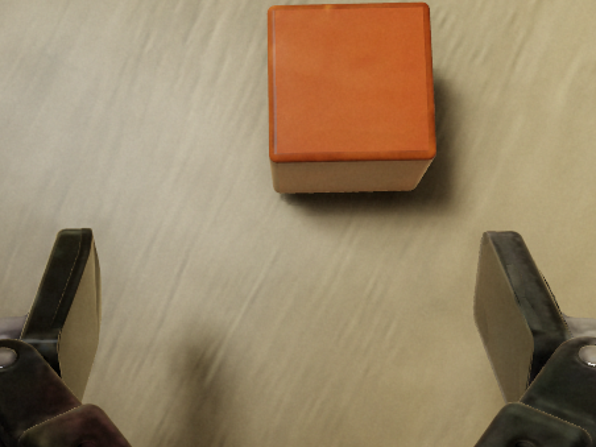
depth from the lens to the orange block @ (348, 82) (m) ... 0.221
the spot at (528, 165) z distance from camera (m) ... 0.260
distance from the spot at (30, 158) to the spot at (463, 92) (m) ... 0.122
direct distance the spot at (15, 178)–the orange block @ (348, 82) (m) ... 0.100
